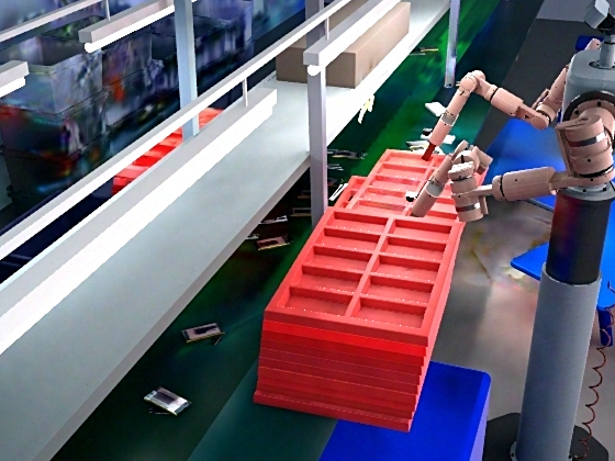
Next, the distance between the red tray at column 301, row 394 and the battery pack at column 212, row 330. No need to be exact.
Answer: 0.4 m
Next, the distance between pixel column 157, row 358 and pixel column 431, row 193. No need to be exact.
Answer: 0.9 m
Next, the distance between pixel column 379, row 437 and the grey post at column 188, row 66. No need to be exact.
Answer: 1.2 m
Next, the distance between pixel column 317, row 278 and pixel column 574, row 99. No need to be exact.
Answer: 0.8 m
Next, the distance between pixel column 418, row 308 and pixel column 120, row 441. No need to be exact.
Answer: 0.8 m
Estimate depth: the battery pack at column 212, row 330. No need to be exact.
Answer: Around 2.4 m.
